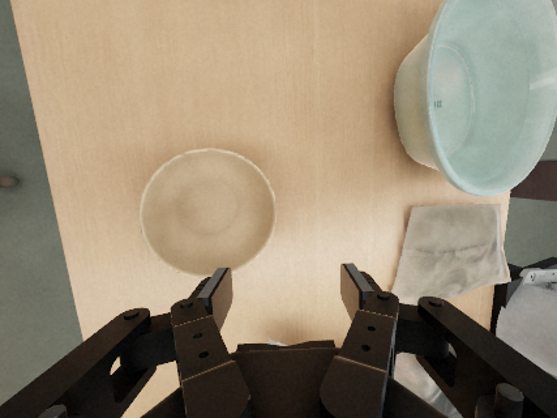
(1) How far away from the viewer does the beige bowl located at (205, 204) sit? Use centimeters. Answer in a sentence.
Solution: The beige bowl located at (205, 204) lies at roughly 23.6 centimeters from the camera.
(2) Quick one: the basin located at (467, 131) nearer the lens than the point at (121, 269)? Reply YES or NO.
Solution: NO.
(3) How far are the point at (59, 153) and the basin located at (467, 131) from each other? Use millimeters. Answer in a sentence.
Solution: Going straight from the point at (59, 153) to the basin located at (467, 131) covers 465 millimeters.
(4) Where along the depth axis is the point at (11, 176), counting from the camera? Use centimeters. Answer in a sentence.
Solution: Looking through the camera, the point at (11, 176) is about 74.2 centimeters away.
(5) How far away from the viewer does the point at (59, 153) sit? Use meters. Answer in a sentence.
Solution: In camera coordinates, the point at (59, 153) has a depth of 0.201 meters.
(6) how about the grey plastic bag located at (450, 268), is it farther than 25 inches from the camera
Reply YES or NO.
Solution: NO.
